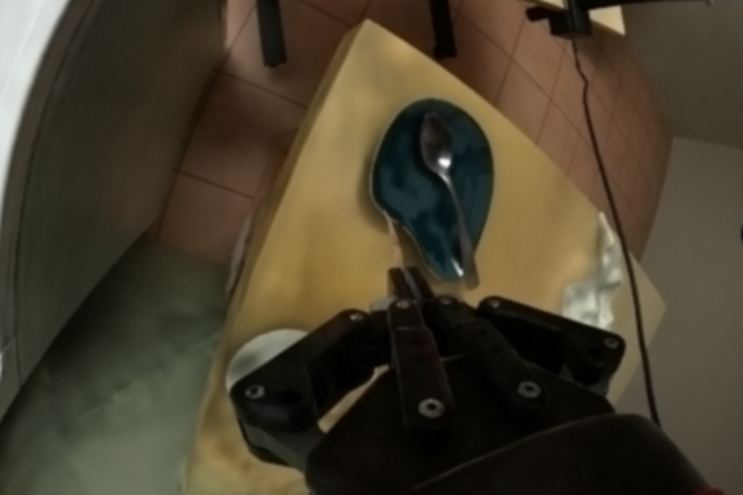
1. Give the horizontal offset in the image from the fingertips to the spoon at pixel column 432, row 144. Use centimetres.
4.2cm right
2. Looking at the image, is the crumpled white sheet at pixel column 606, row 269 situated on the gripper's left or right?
right
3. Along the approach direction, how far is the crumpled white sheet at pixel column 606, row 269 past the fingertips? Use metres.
approx. 0.190m
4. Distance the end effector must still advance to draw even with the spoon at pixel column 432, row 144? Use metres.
approx. 0.101m
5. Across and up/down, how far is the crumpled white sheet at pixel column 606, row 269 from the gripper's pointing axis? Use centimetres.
36.3cm right / 8.0cm down
